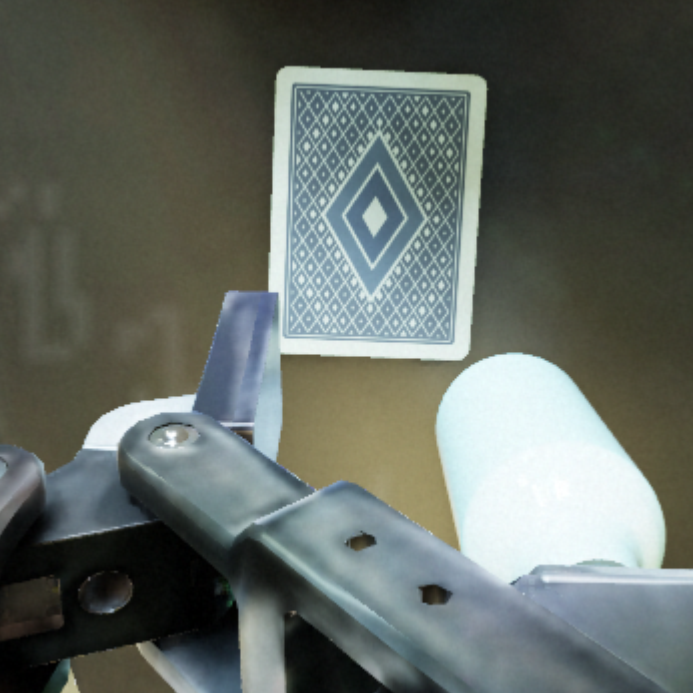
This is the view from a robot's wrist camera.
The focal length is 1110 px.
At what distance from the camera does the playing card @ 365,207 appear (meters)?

I'd say 0.337 meters.

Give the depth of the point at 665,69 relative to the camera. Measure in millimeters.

328 millimeters or so.

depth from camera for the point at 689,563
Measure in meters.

Around 0.364 meters.

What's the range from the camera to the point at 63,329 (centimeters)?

The camera is 34.9 centimeters from the point at 63,329.

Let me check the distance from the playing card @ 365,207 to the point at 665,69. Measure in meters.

My estimate is 0.100 meters.

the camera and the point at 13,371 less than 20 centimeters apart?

no

